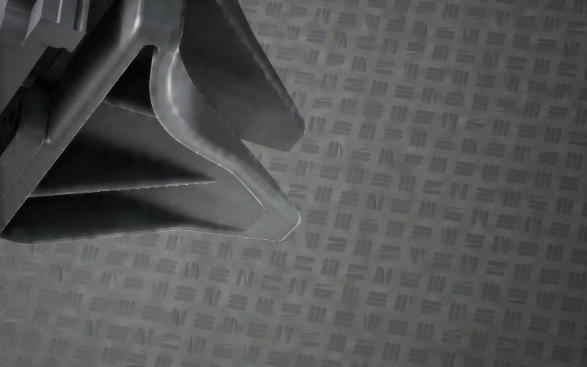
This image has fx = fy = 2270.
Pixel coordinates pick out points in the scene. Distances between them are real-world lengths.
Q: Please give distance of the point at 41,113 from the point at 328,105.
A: About 9.3 inches apart.
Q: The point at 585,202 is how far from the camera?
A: Roughly 27.6 inches.
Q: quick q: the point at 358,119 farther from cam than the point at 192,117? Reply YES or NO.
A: YES.
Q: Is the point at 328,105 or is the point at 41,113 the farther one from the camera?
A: It would be the point at 328,105.
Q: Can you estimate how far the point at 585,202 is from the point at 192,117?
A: roughly 8.7 inches
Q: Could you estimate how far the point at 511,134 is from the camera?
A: 28.3 inches from the camera.
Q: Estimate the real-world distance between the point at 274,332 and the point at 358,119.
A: approx 3.2 inches
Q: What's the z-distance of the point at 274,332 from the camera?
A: Maybe 27.0 inches.
